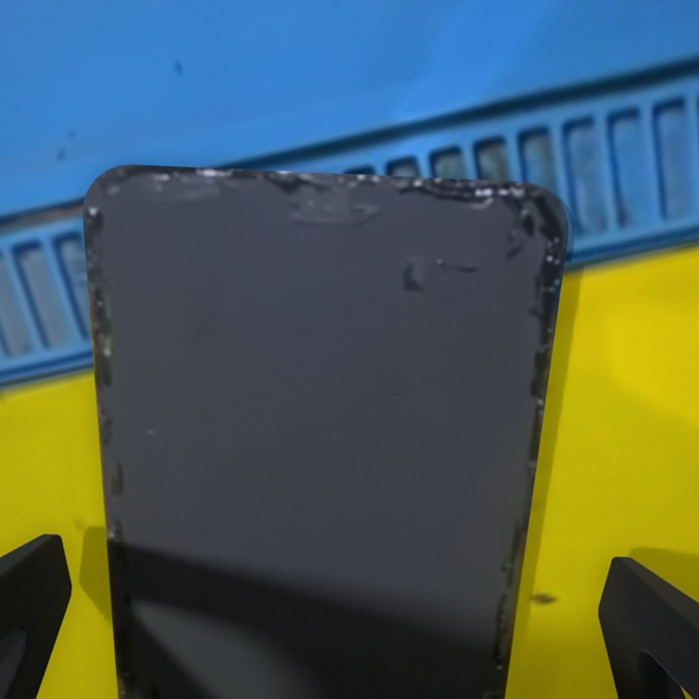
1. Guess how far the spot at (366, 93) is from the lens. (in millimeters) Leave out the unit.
90
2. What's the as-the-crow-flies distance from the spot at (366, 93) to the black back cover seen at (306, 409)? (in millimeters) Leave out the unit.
50
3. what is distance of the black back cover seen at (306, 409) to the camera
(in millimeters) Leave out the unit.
101
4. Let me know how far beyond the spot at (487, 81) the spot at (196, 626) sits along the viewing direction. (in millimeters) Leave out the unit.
23
